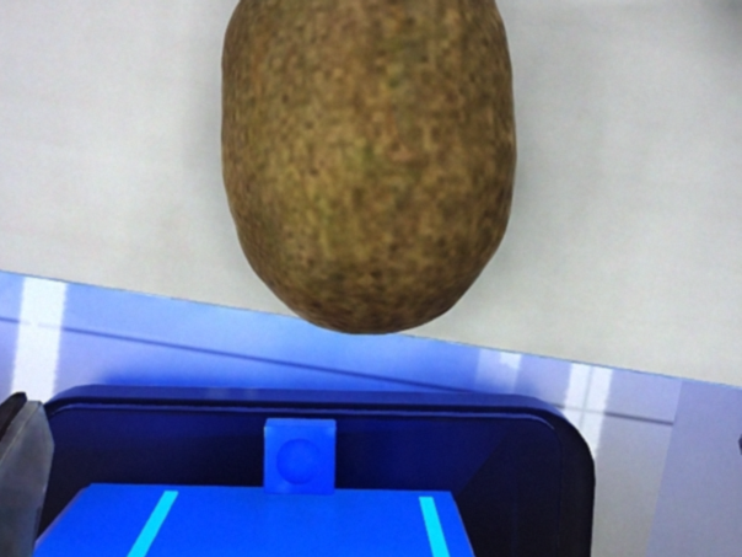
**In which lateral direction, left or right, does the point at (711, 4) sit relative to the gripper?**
right

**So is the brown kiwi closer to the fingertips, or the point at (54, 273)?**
the brown kiwi

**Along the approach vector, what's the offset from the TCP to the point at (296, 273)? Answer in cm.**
4.4 cm

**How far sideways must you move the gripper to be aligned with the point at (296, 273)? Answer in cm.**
left: 1.1 cm

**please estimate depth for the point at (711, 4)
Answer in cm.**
18.5 cm

